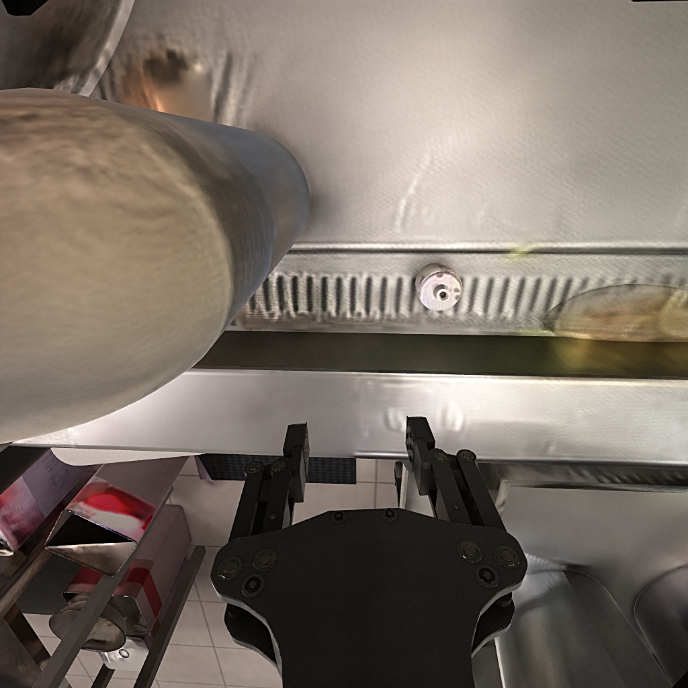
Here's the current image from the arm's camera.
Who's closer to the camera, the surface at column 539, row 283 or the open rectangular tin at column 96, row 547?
surface at column 539, row 283

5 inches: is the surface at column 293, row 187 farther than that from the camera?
Yes

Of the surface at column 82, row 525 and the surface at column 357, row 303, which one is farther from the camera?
surface at column 82, row 525

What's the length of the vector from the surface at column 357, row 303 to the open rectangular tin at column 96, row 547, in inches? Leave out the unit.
46.9

